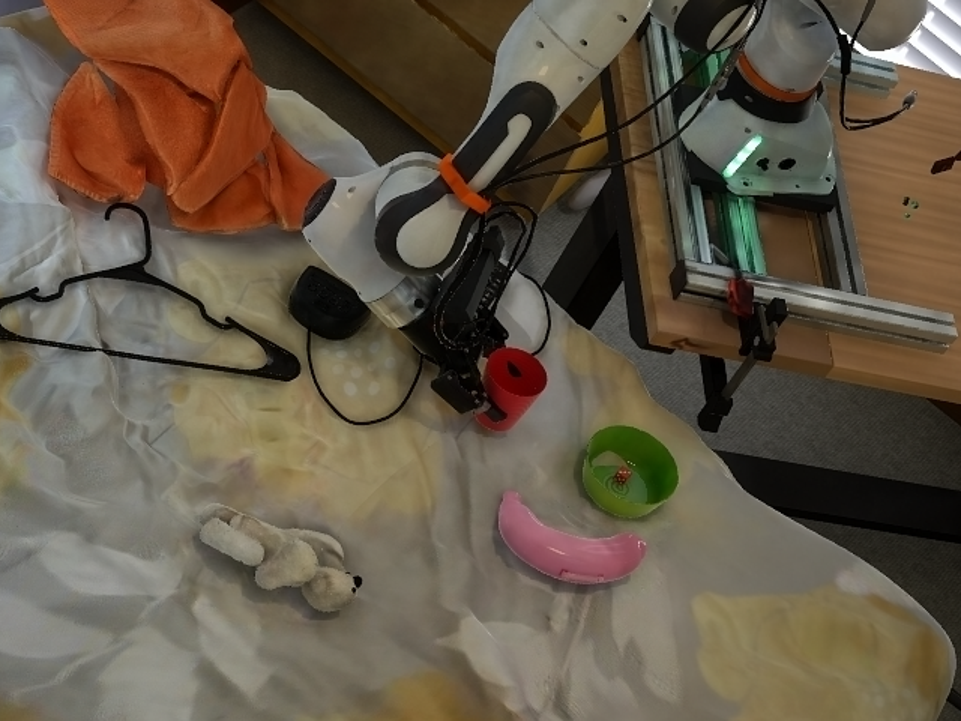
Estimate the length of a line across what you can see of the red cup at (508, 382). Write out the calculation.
Real span ~ 10.2 cm
Opposite edges: (479, 422), (530, 354)
Apparent span = sqrt((530 - 479)**2 + (422 - 354)**2) = 85 px
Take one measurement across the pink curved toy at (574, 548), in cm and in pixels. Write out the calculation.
Real span ~ 17.1 cm
Opposite edges: (498, 521), (635, 570)
Apparent span = sqrt((635 - 498)**2 + (570 - 521)**2) = 145 px
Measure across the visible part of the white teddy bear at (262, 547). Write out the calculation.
Real span ~ 19.0 cm
Opposite edges: (201, 523), (360, 587)
Apparent span = sqrt((360 - 201)**2 + (587 - 523)**2) = 171 px
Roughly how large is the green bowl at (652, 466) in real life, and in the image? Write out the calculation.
Real span ~ 11.7 cm
Opposite edges: (593, 437), (660, 504)
Apparent span = sqrt((660 - 593)**2 + (504 - 437)**2) = 95 px
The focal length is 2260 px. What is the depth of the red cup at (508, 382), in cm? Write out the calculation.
Distance = focal length * real span / apparent span = 2260 * 10.2 / 85 = 271.2 cm
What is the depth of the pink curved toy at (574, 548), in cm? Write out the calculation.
Distance = focal length * real span / apparent span = 2260 * 17.1 / 145 = 266.5 cm
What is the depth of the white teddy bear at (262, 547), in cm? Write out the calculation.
Distance = focal length * real span / apparent span = 2260 * 19.0 / 171 = 251.1 cm
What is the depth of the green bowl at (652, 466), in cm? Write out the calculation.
Distance = focal length * real span / apparent span = 2260 * 11.7 / 95 = 278.3 cm
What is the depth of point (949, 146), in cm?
325.2
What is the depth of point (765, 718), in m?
2.62
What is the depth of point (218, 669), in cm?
244.8
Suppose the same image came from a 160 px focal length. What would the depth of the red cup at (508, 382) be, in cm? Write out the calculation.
Distance = focal length * real span / apparent span = 160 * 10.2 / 85 = 19.2 cm
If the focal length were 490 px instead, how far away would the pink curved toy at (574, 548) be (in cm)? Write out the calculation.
Distance = focal length * real span / apparent span = 490 * 17.1 / 145 = 57.8 cm
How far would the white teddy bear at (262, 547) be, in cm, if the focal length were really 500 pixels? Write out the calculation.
Distance = focal length * real span / apparent span = 500 * 19.0 / 171 = 55.6 cm
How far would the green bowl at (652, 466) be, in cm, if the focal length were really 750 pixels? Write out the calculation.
Distance = focal length * real span / apparent span = 750 * 11.7 / 95 = 92.4 cm
